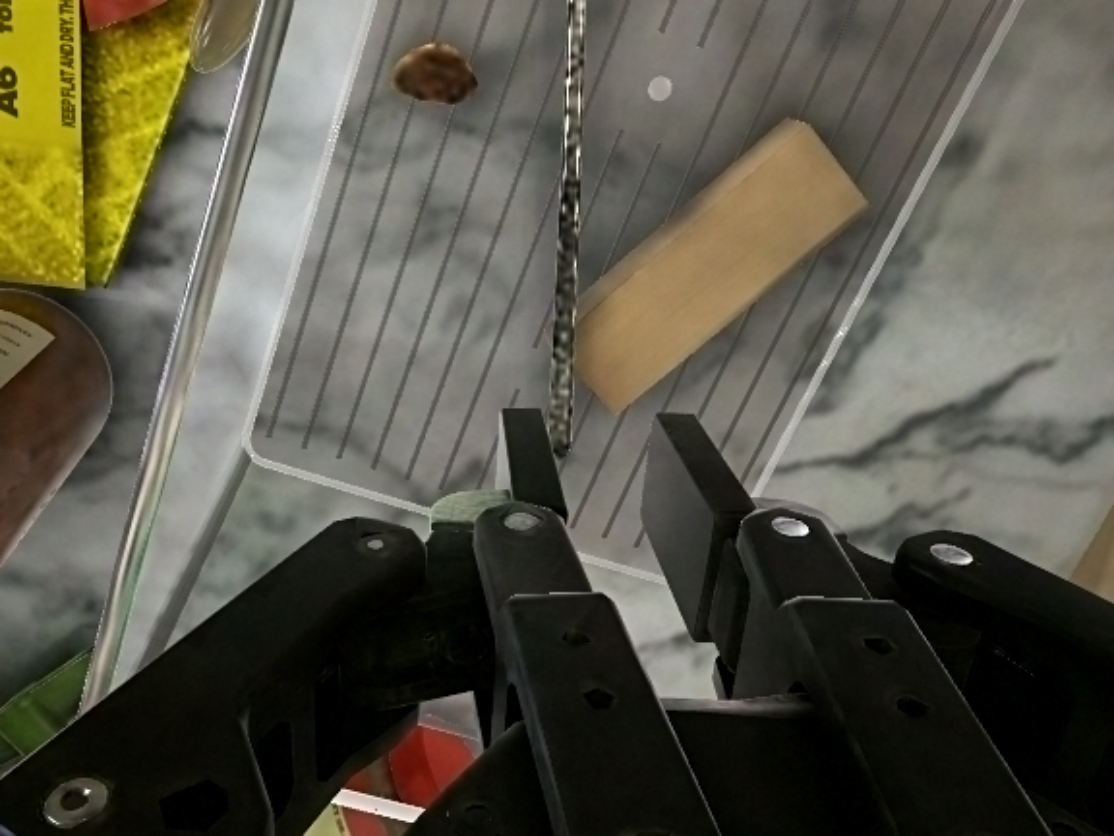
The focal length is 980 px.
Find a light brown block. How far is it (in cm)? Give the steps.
Pixel: (687, 258)
Endpoints: (669, 220), (743, 311)
Size in pixels = √((743 − 669)² + (311 − 220)²) = 117 px
True size ≈ 2.8 cm
Depth = focal length × true size / size in pixels = 980 × 2.8 / 117 = 23.5 cm
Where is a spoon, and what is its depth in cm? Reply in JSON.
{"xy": [575, 59], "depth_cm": 21.2}
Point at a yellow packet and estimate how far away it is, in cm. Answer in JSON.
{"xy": [117, 103], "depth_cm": 22.7}
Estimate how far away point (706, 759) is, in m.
0.091
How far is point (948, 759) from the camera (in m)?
0.082
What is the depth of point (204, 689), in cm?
9.3
